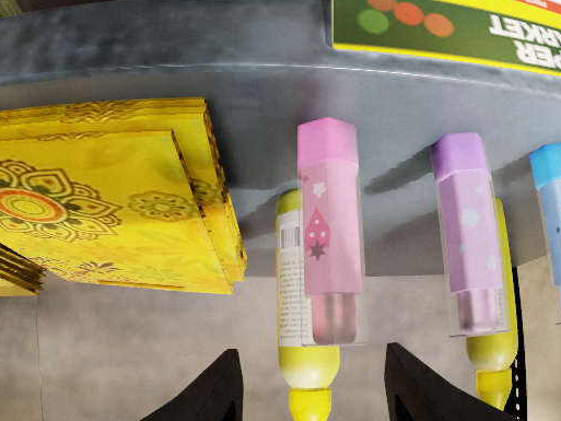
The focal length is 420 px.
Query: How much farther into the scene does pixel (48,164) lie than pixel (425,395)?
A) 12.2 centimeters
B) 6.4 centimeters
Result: B
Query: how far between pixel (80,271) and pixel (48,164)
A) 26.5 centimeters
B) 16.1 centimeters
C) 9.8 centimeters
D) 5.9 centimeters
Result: B
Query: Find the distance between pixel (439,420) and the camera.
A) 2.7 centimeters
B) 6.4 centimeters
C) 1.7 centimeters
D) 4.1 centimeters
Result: B
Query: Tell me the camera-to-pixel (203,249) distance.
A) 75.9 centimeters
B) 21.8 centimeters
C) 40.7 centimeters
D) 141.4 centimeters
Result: B
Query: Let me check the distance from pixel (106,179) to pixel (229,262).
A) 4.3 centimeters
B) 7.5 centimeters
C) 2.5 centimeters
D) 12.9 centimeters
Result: D
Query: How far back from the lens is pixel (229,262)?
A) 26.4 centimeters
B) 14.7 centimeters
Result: A
